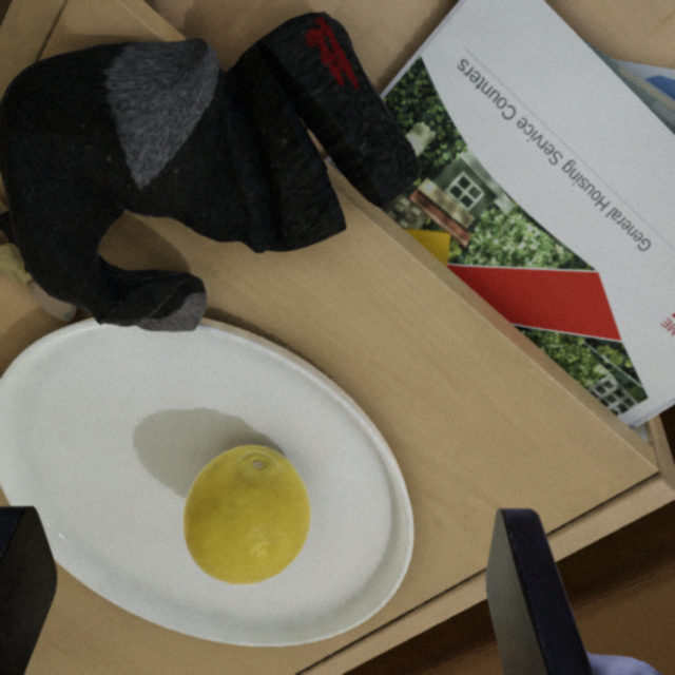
[INFO] camera distance the yellow lemon located at (258, 492) minus the flat grey-green rectangle located at (654, 97) (cm): 5.6
[INFO] true distance the flat grey-green rectangle located at (654, 97) to the yellow lemon located at (258, 492) (cm): 25.4
[INFO] the crumpled black cloth located at (82, 104) camera distance (cm): 26.2
[INFO] distance from camera to pixel (662, 608) (cm): 44.6
[INFO] which nearer pixel (132, 362) vs pixel (500, 569): pixel (500, 569)
[INFO] pixel (92, 192)/pixel (611, 446) farther from lens: pixel (611, 446)
